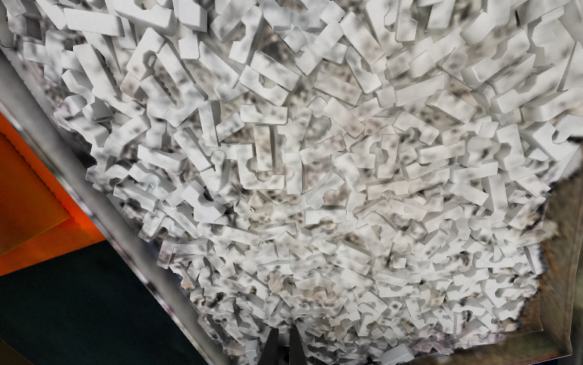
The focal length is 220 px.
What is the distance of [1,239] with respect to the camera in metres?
0.08

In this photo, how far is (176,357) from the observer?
0.16 m

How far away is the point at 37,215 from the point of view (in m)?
0.10

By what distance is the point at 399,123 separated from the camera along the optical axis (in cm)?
8.0

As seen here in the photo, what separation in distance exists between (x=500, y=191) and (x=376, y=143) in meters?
0.06

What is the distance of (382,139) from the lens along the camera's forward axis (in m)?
0.08

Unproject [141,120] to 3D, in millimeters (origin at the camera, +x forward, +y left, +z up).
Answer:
(81, 55, 23)

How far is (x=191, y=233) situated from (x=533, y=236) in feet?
0.52

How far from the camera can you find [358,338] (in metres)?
0.13

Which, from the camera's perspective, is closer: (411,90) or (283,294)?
(411,90)

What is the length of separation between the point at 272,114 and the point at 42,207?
0.366 ft

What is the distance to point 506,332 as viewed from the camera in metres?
0.13

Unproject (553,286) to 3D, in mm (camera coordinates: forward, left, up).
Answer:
(108, -128, -50)

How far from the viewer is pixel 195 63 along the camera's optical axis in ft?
0.26

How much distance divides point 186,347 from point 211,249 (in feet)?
0.35

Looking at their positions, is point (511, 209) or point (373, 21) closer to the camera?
point (373, 21)
